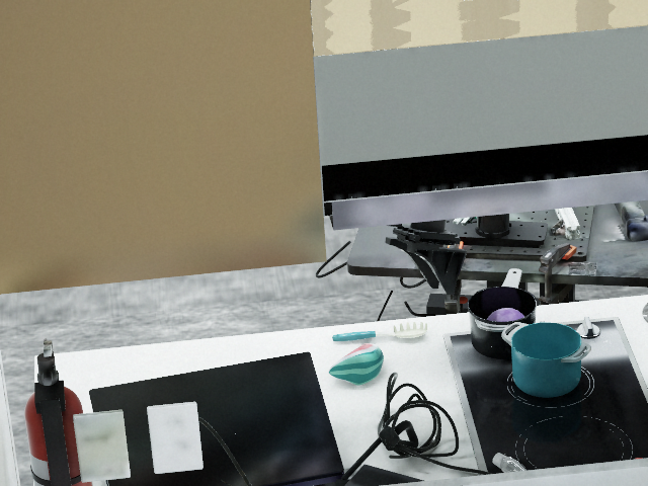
Range to the coiled black cable at pixel (x=389, y=436) (feet)? Leave out the unit.
11.4

what depth is the teal pot at pixel (x=541, y=371) at
Answer in feet. Leave out the unit.
11.8

Looking at this photo, what's the depth of the teal utensil at pixel (x=365, y=334) (feet)? Leave out the unit.
12.5

Please tell me the depth of the point at (x=114, y=167) as seen from the camera. Answer in feet. Leave out the unit.
9.7

